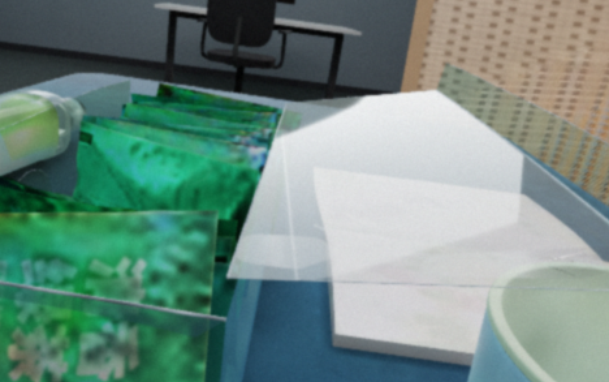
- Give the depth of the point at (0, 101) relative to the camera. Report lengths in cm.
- 38.3 cm
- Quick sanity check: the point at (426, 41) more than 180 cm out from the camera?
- no
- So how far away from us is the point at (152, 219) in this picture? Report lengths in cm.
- 12.9 cm
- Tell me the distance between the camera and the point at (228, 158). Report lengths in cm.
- 25.0 cm
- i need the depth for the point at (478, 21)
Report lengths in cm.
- 93.7 cm
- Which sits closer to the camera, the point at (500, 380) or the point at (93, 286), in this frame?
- the point at (500, 380)
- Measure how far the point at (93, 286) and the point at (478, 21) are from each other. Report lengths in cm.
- 93.8 cm
